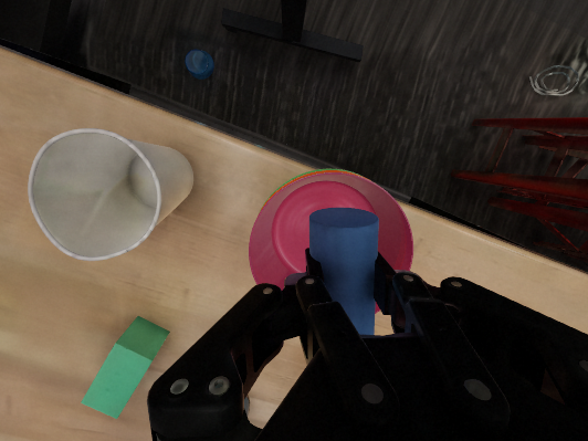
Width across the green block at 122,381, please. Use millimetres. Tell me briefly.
Approximately 37 mm.
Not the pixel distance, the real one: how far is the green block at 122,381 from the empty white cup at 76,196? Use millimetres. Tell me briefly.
About 180 mm, straight-line.
